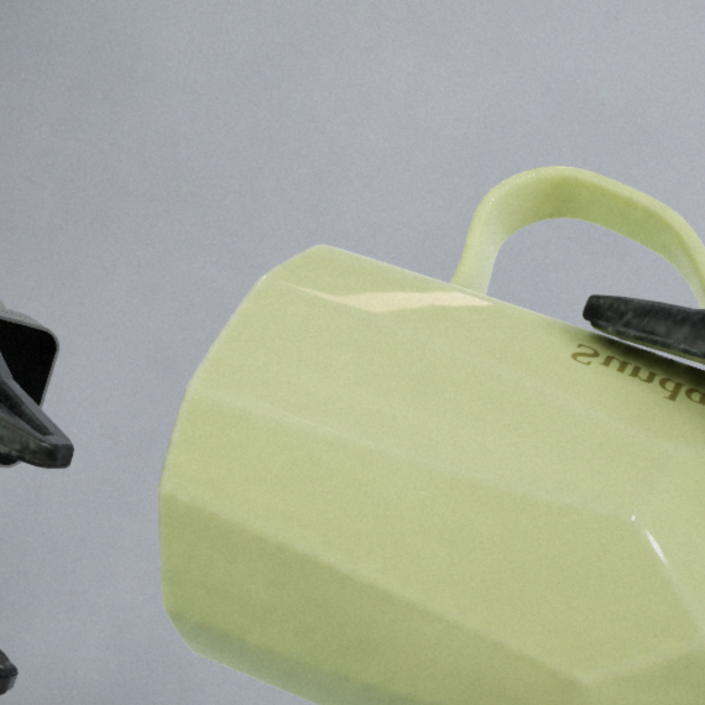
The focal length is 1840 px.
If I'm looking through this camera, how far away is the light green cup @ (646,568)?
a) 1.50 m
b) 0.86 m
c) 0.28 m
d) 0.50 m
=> c) 0.28 m
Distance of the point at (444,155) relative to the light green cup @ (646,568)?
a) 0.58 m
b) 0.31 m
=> a) 0.58 m
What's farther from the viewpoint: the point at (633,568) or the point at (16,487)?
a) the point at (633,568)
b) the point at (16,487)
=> b) the point at (16,487)
